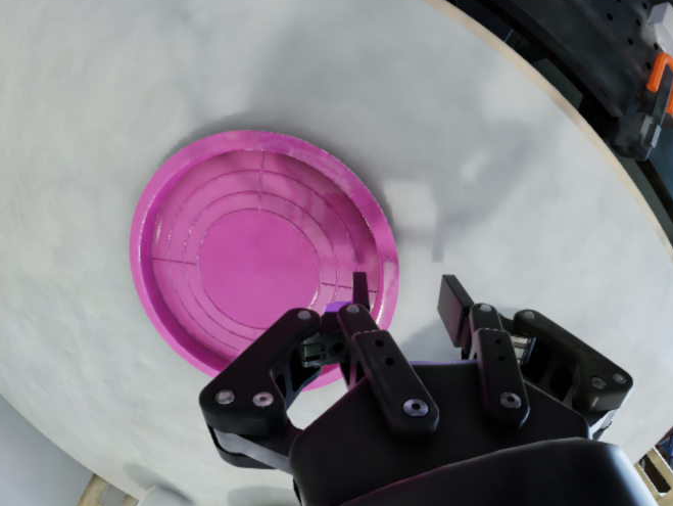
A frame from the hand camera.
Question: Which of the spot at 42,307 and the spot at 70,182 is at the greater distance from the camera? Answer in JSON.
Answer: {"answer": "spot at 42,307"}

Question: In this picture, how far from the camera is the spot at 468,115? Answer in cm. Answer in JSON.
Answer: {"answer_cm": 16.0}

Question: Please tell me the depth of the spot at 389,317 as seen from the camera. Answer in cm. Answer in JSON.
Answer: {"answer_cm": 18.5}

